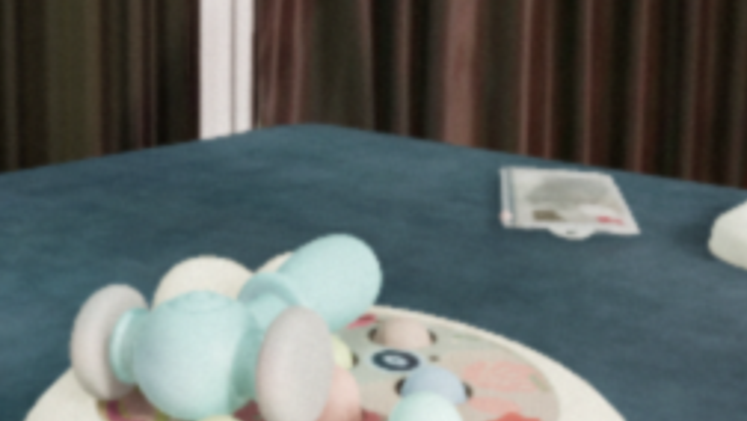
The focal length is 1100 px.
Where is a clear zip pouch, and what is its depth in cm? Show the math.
Pixel: (561, 188)
Endpoints: (501, 203), (625, 203)
Size in pixels = 625 - 501 = 124 px
Real size ≈ 8.6 cm
Distance from the camera = focal length * real size / size in pixels = 1100 * 8.6 / 124 = 76.3 cm
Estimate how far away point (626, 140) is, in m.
1.003
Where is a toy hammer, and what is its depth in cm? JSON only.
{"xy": [120, 339], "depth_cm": 32.1}
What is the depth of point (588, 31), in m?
1.003
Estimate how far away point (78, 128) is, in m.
1.265
